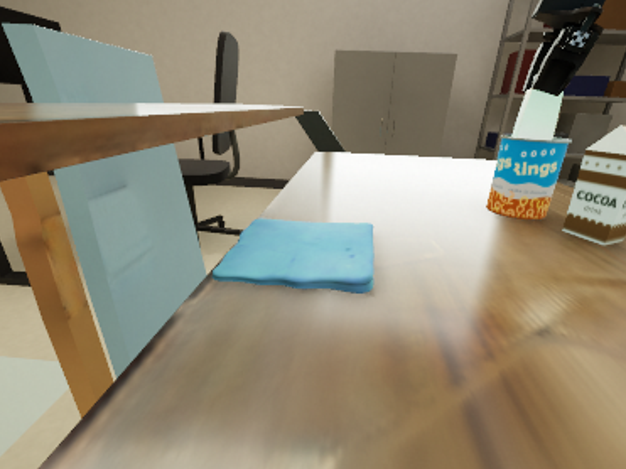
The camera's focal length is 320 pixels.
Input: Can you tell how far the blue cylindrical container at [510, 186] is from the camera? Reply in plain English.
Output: 340 millimeters from the camera.
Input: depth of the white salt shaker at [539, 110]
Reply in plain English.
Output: It's about 322 millimeters away.
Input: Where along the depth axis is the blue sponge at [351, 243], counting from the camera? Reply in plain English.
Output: Looks like 244 millimeters.
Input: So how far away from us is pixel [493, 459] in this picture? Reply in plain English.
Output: It's 103 millimeters away.
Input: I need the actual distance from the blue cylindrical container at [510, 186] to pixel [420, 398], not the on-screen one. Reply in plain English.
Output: Close to 298 millimeters.
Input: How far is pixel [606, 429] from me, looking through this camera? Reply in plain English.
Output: Maybe 113 millimeters.
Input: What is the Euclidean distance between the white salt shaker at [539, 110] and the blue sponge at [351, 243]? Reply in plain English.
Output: ~252 millimeters
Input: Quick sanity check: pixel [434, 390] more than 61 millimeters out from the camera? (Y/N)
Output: Y
